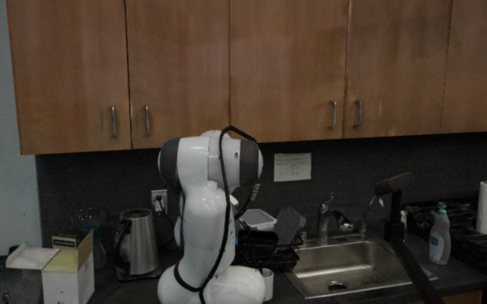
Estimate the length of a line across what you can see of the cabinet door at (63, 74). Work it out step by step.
Actual span ≈ 34.4 cm
Edges: (13, 77), (127, 72)
Span in the image = sqrt((127 - 13)^2 + (77 - 72)^2) = 114 px
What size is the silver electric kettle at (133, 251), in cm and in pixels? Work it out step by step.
Actual span ≈ 24.6 cm
Edges: (128, 209), (136, 275)
Span in the image = sqrt((136 - 128)^2 + (275 - 209)^2) = 66 px
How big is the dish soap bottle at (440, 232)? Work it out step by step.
Actual span ≈ 24.9 cm
Edges: (440, 202), (440, 264)
Span in the image = 264 - 202 = 62 px
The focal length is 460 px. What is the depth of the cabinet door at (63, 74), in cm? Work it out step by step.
Distance from the camera = focal length * actual span / span in the image = 460 * 34.4 / 114 = 138.8 cm
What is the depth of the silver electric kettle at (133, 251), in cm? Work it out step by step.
Distance from the camera = focal length * actual span / span in the image = 460 * 24.6 / 66 = 171.5 cm
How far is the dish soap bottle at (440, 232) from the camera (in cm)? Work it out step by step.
Distance from the camera = focal length * actual span / span in the image = 460 * 24.9 / 62 = 184.7 cm
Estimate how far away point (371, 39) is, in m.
1.730
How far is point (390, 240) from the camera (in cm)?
114.8
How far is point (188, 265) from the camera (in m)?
0.986
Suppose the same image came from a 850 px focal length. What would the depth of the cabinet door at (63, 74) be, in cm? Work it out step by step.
Distance from the camera = focal length * actual span / span in the image = 850 * 34.4 / 114 = 256.5 cm
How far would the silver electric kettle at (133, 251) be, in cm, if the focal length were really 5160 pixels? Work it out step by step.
Distance from the camera = focal length * actual span / span in the image = 5160 * 24.6 / 66 = 1923.3 cm
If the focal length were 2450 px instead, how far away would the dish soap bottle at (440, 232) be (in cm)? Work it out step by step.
Distance from the camera = focal length * actual span / span in the image = 2450 * 24.9 / 62 = 984.0 cm
